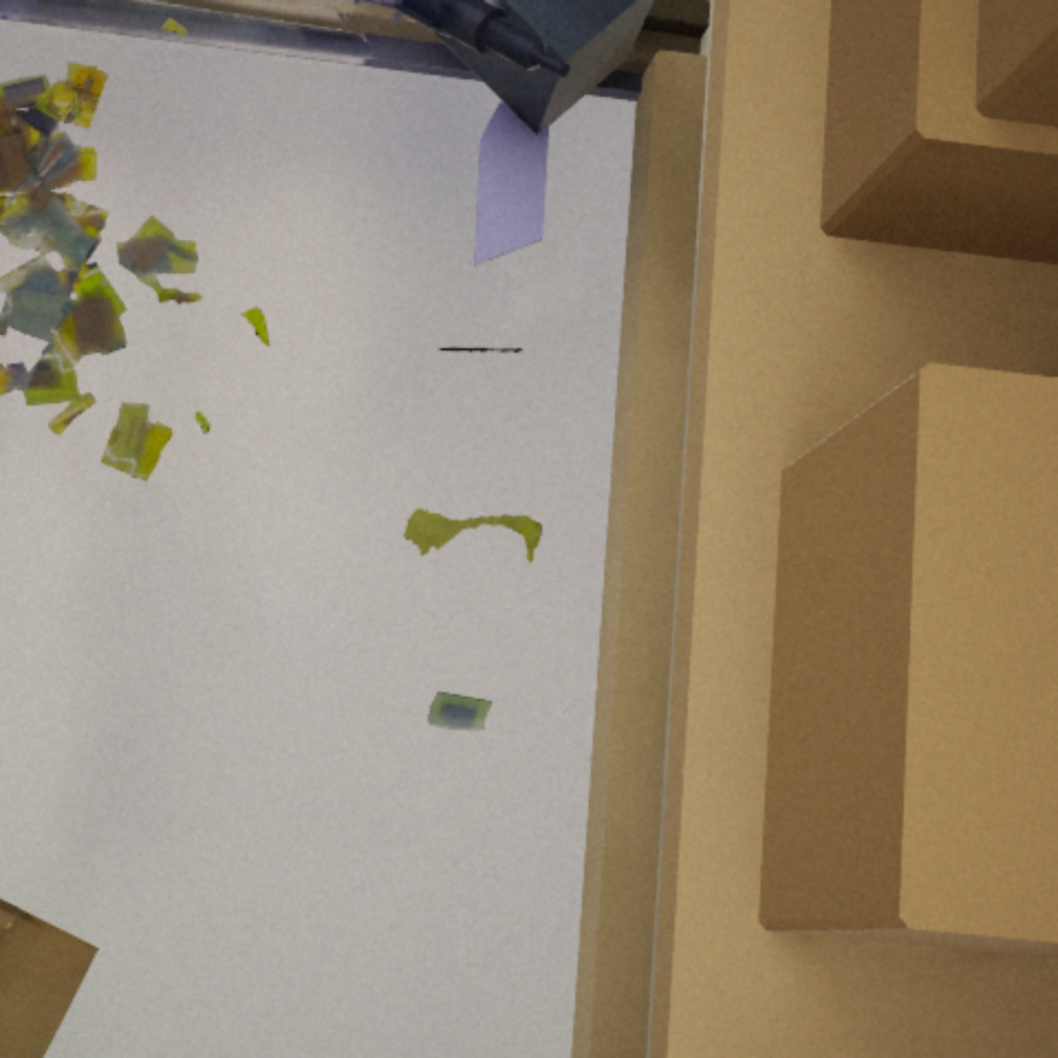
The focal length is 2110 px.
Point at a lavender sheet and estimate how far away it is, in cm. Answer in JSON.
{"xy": [525, 164], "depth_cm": 163.8}
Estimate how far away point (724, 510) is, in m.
0.773
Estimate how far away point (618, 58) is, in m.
1.646
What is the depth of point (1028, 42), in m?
0.664
